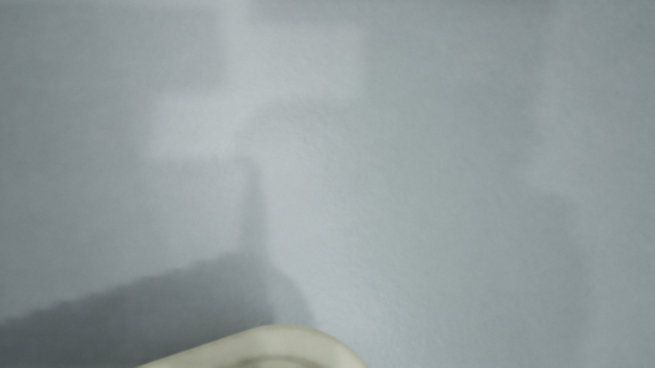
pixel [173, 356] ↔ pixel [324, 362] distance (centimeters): 3.3
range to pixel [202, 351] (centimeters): 13.1
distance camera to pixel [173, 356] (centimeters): 13.0
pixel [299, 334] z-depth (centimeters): 13.6
